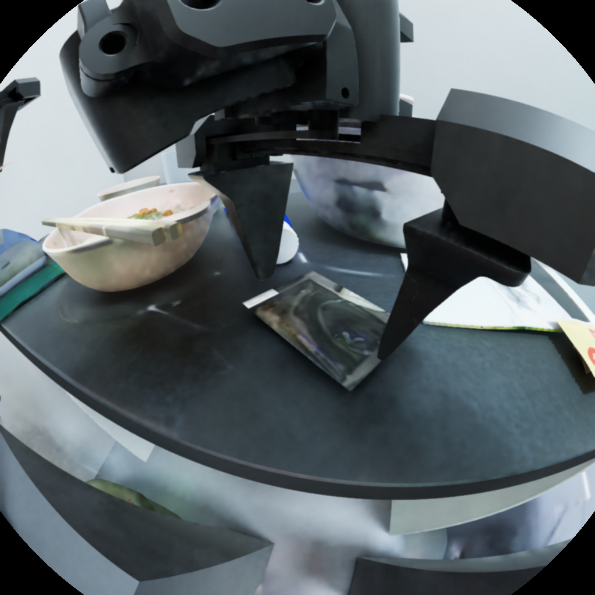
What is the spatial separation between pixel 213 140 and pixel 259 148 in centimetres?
2.4

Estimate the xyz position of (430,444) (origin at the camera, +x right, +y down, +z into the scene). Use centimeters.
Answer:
(5.4, 6.0, 8.1)

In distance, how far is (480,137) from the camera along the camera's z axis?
2.8 centimetres

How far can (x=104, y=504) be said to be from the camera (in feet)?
0.340

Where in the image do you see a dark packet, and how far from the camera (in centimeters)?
[330, 308], 14.0 centimeters

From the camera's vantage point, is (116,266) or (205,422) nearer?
(205,422)

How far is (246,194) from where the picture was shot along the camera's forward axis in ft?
0.419

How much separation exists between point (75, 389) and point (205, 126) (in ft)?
0.522

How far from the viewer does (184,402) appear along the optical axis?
0.097 metres

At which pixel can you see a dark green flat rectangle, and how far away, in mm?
(17,298), 144 mm

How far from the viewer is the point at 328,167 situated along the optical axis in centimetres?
18.4

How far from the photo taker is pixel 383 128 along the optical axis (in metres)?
0.062

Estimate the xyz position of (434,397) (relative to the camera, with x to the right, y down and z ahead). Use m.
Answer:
(0.064, 0.046, 0.100)

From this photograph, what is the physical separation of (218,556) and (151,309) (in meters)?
0.211

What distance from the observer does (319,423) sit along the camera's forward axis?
0.093 m

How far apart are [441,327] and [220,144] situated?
163 mm

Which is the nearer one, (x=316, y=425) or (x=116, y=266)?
(x=316, y=425)

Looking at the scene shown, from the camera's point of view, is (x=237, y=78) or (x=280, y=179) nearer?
(x=237, y=78)

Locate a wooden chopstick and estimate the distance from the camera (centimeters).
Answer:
[155, 237], 9.3 centimeters

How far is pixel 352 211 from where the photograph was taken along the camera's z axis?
20.3cm
